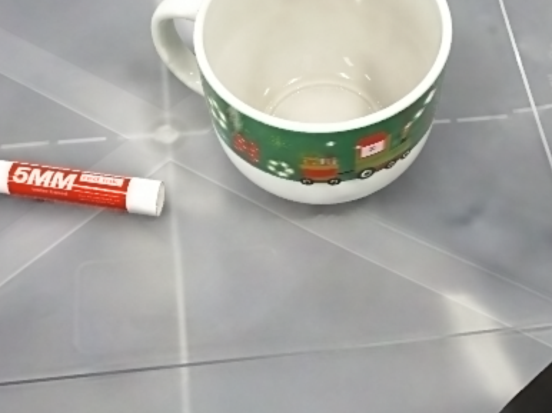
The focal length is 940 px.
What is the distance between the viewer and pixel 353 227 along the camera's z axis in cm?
48.6

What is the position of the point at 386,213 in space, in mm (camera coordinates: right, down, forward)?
(58, 4, 490)

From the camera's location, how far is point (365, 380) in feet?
1.424

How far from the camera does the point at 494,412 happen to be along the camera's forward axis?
0.424 metres

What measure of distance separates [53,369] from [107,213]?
9.1 centimetres

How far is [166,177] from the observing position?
50.1 cm

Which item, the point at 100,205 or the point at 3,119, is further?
the point at 3,119

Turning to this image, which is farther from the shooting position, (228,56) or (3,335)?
(228,56)

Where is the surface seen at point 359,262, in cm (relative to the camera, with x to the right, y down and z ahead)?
(4.2, 2.8, 47.3)

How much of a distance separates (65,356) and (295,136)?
0.152 meters

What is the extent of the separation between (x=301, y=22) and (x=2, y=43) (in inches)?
7.04

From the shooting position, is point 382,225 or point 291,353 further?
point 382,225

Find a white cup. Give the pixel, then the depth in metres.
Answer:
(293, 80), 0.522 metres

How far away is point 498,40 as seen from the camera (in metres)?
0.550

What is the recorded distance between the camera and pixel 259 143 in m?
0.429

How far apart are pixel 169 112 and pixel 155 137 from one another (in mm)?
19

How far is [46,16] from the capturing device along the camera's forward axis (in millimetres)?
562

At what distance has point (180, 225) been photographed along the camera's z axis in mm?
484
